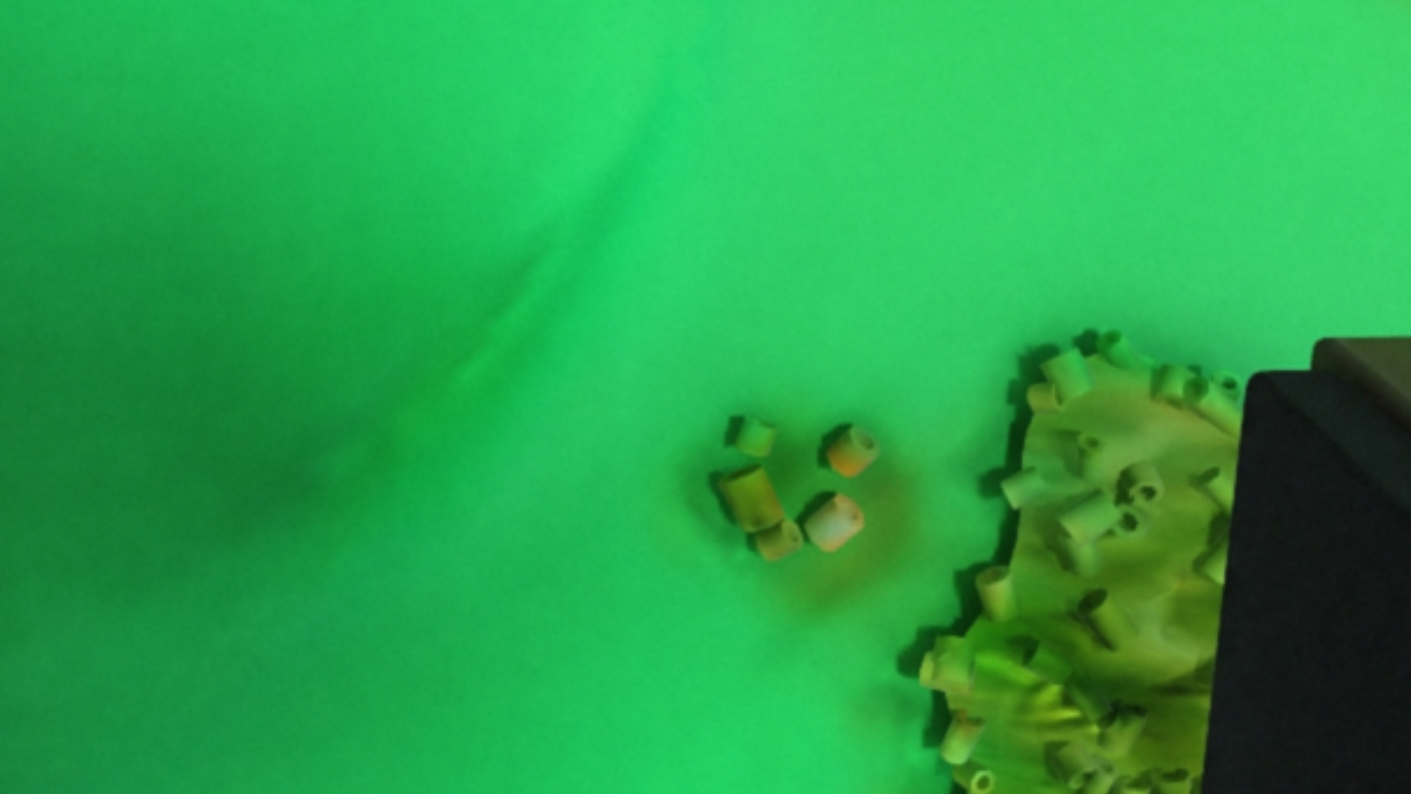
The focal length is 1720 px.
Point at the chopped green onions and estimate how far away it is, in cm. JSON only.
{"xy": [1116, 683], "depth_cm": 20.8}
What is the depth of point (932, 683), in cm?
21.2
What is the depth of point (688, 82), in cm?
19.7
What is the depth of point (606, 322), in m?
0.204
